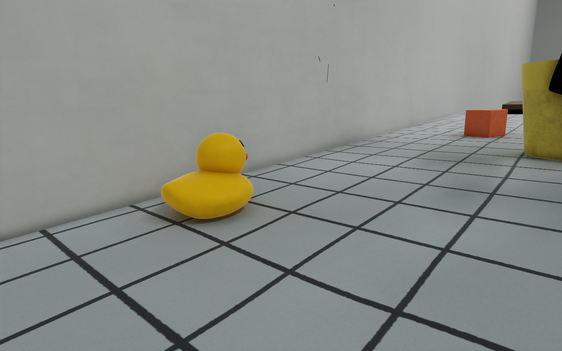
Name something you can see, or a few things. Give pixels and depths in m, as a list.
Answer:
- yellow rubber duck (185, 196): 0.162 m
- orange block (488, 118): 0.424 m

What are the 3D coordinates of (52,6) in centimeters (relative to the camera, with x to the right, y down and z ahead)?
(-11.4, -8.4, 16.4)

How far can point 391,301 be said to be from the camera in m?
0.10

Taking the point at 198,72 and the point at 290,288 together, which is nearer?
the point at 290,288

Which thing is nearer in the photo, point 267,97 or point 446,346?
point 446,346

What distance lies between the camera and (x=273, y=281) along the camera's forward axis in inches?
4.43

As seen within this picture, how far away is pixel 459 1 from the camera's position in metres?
0.81

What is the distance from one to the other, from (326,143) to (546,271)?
0.943ft

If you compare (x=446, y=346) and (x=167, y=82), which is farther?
(x=167, y=82)

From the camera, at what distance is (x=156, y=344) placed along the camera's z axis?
8.5 cm

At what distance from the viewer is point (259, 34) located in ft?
0.92

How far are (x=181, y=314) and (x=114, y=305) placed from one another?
2.3cm

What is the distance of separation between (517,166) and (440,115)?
22.64 inches

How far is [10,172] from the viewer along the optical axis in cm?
15.8

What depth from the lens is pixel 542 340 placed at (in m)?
0.08

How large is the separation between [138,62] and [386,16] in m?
0.40

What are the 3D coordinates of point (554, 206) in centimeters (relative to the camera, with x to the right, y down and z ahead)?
(14.3, 1.6, 17.2)

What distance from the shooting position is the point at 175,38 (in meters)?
0.22
